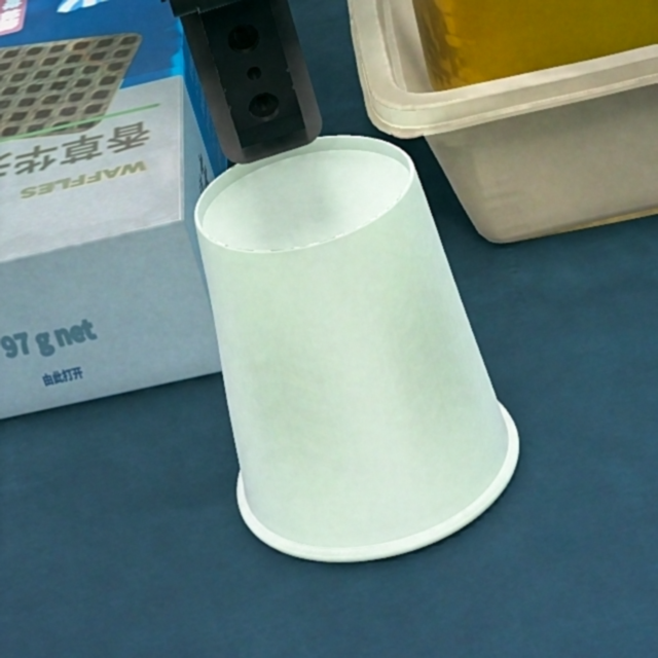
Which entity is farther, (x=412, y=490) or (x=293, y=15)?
(x=293, y=15)

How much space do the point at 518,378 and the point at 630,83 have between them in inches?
3.35

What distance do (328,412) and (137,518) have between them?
0.263 feet

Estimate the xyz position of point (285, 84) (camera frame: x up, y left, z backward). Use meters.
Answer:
(0.050, 0.009, -0.462)

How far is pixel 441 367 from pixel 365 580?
55 mm

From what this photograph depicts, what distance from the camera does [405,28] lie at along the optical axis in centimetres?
70.4

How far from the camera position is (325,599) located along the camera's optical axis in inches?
21.41

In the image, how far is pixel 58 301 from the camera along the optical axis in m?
0.62

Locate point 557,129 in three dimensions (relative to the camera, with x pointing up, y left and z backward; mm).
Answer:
(56, -64, -629)

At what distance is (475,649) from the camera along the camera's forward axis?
1.694 ft

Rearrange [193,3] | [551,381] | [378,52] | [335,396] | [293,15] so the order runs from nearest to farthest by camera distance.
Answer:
[193,3], [335,396], [551,381], [378,52], [293,15]

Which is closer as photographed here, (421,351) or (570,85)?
(421,351)

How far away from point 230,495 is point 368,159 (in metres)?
0.10

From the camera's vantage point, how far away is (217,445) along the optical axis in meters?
0.61

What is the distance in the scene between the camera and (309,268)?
1.697 ft

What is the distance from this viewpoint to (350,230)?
51.6cm

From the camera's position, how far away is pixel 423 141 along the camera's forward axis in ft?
2.38
